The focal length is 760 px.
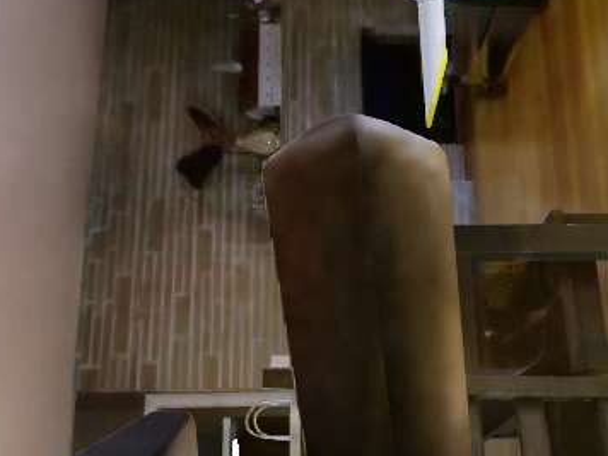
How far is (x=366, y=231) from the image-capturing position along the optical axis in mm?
68

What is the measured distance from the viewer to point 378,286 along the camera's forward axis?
6.6 cm

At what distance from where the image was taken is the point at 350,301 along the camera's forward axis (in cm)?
6.7

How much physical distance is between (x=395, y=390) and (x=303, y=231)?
0.056 ft

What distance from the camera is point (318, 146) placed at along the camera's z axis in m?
0.07

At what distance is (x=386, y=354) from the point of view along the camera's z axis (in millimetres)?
65

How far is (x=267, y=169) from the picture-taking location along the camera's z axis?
7.5 cm

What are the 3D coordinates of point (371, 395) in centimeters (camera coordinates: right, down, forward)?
(0.6, 1.4, 6.4)

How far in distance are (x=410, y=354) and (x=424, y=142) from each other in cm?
2.2

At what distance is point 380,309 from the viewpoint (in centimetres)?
6.6

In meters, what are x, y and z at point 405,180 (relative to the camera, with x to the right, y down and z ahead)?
(0.010, -0.004, 0.071)

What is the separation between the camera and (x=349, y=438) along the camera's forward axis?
6.4 cm

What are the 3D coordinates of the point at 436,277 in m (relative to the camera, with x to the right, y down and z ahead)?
(0.012, 0.005, 0.070)

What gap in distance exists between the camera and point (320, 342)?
0.222 feet
